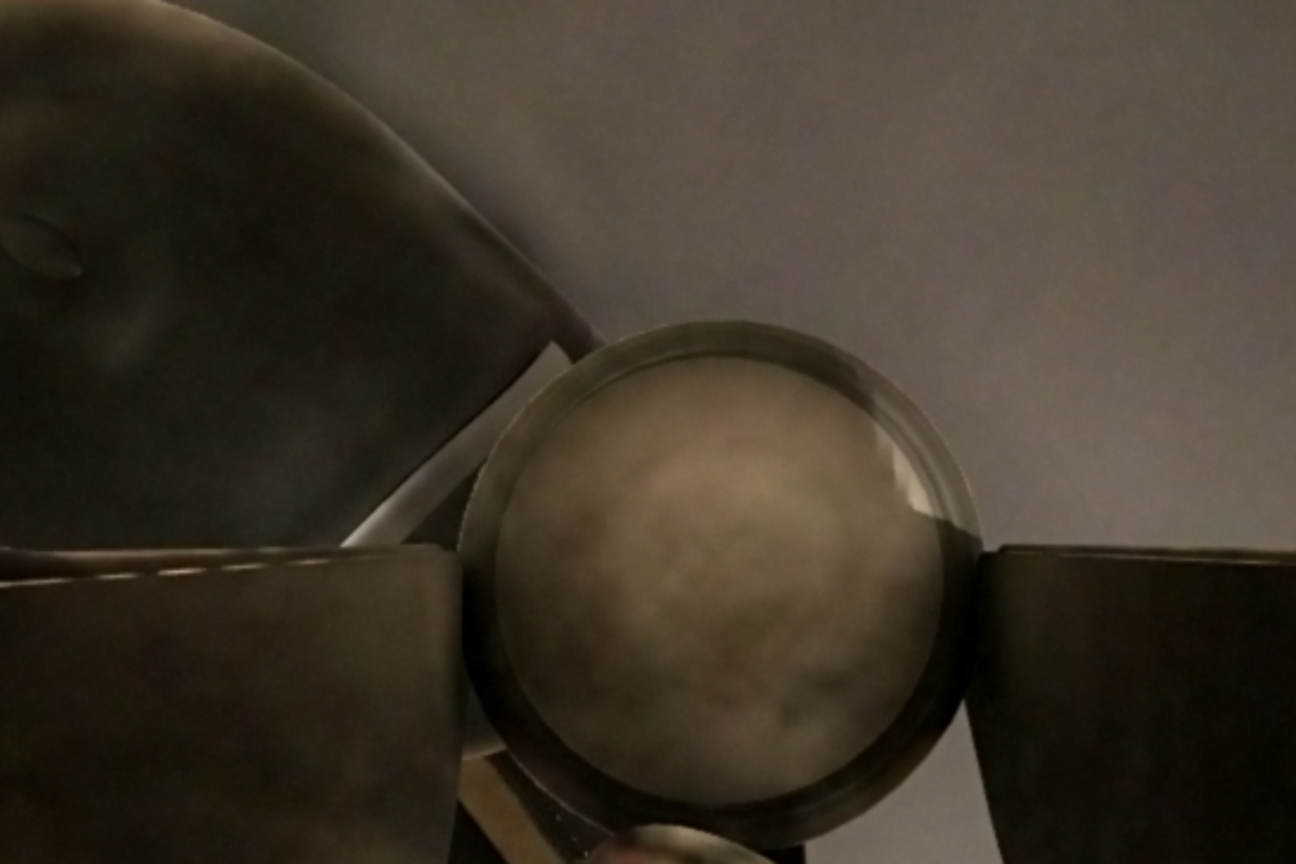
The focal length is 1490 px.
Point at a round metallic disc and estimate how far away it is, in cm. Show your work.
Pixel: (702, 529)
Opposite edges: (464, 656), (977, 656)
Size in pixels = 977 − 464 = 513 px
True size ≈ 3.4 cm
Depth = focal length × true size ÷ size in pixels = 1490 × 3.4 ÷ 513 = 9.9 cm
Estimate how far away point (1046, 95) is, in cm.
17.7
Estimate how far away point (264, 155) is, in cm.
14.1
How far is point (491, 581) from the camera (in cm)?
9.9
